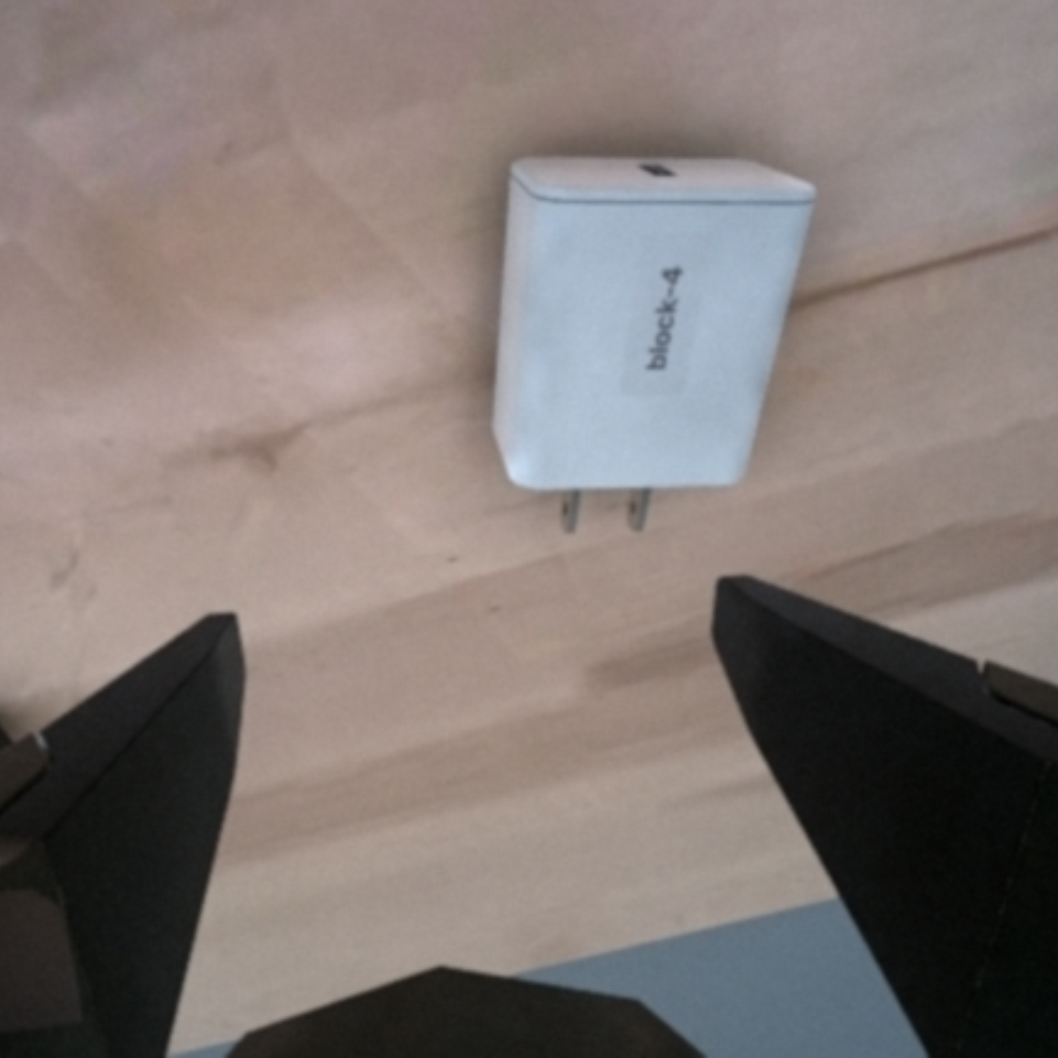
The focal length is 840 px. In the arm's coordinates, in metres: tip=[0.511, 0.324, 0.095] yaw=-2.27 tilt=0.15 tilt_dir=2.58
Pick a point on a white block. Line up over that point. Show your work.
White block: pixel (633, 273)
Spot straight below the gripper: (438, 444)
Error right in the picture ≈ 0.027 m
Error up in the picture ≈ 0.038 m
Picture right, in the arm's axes = (cos(yaw), sin(yaw)) = (cos(-2.27), sin(-2.27)) = (-0.644, -0.765)
Picture up, in the arm's axes = (-sin(yaw), cos(yaw)) = (0.765, -0.644)
Move = error right × picture right + error up × picture up = 0.027 × (-0.644, -0.765) + 0.038 × (0.765, -0.644) = (0.012, -0.045) m
Target = tip + move = (0.511, 0.324) + (0.012, -0.045) = (0.523, 0.279) m
Distance to move = √(0.012² + (-0.045)²) = 0.047 m
Already lined up (within 0.02 m)? 0.047 ≥ 0.02, so no
